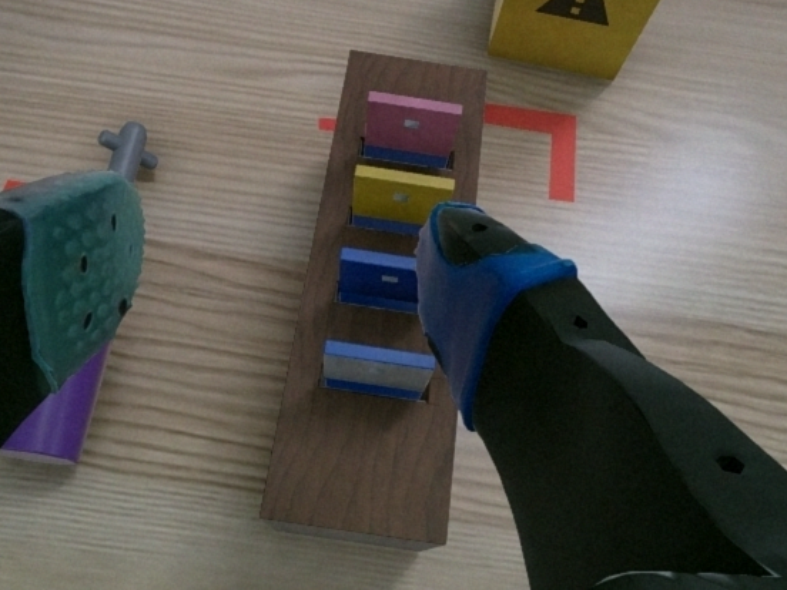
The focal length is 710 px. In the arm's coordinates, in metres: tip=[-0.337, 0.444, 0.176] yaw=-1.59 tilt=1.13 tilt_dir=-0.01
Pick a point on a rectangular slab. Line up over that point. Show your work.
Rectangular slab: at (411, 123)
Spot straight below the gripper: (304, 333)
Error right in the picture ≈ 0.027 m
Error up in the picture ≈ 0.060 m
Picture right, in the arm's axes = (cos(yaw), sin(yaw)) = (cos(-1.59), sin(-1.59)) = (-0.019, -1.000)
Picture up, in the arm's axes = (-sin(yaw), cos(yaw)) = (1.000, -0.019)
Move = error right · picture right + error up · picture up = 0.027 · (-0.019, -1.000) + 0.060 · (1.000, -0.019) = (0.059, -0.028) m
Goal = tip + move = (-0.337, 0.444) + (0.059, -0.028) = (-0.278, 0.416) m
Length of the move = √(0.059² + (-0.028)²) = 0.065 m
Lined up already (within 0.02 m)? 0.065 ≥ 0.02, so no
